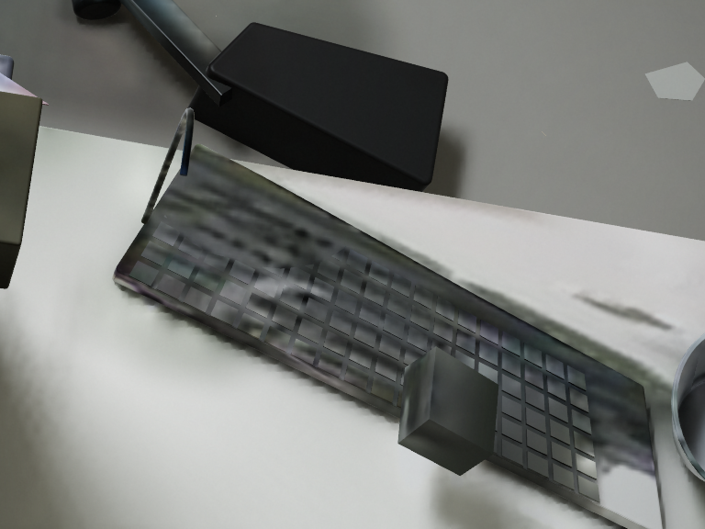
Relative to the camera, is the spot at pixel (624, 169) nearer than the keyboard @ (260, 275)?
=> no
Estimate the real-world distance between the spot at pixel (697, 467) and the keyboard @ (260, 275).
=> around 39 centimeters
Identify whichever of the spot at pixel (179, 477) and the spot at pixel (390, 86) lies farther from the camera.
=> the spot at pixel (390, 86)
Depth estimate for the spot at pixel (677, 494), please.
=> around 151 centimeters
